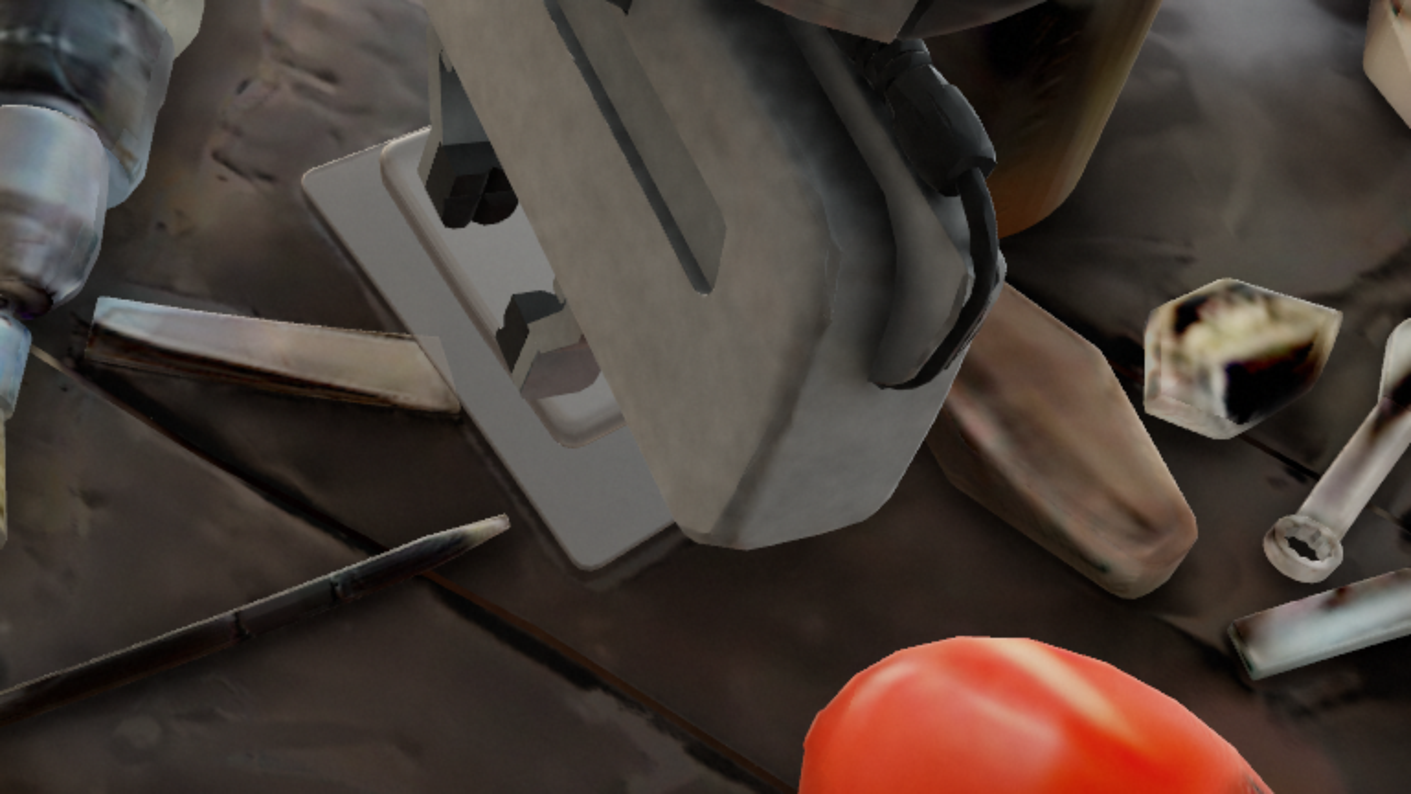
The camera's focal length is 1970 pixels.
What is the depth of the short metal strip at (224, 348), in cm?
52.5
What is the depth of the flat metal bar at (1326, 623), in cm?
51.5
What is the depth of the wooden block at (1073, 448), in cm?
52.0
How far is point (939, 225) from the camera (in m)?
0.280
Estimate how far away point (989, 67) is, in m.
0.492
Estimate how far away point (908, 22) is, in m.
0.193
